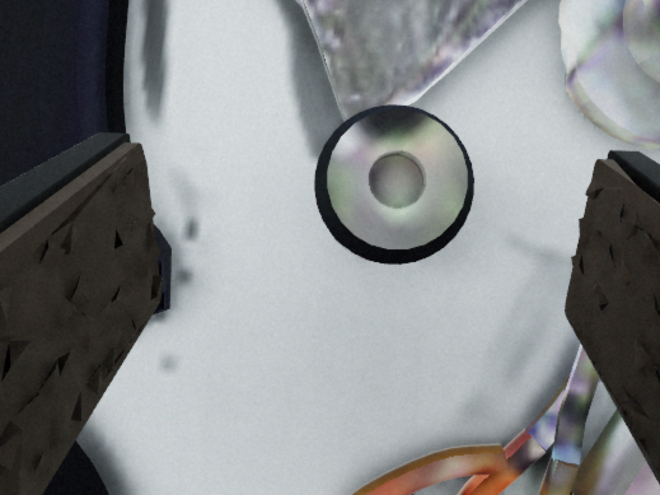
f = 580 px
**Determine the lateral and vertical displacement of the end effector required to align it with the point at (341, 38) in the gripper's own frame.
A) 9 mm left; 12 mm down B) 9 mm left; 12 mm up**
B

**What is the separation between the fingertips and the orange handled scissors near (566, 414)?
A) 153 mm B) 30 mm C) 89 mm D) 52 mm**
A

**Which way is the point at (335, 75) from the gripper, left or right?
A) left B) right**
A

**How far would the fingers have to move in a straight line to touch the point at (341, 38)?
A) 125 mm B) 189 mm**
A

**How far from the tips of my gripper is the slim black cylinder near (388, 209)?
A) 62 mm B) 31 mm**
B

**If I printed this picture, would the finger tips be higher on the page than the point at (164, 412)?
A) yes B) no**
A

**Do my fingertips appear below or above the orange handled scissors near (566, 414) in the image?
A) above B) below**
A

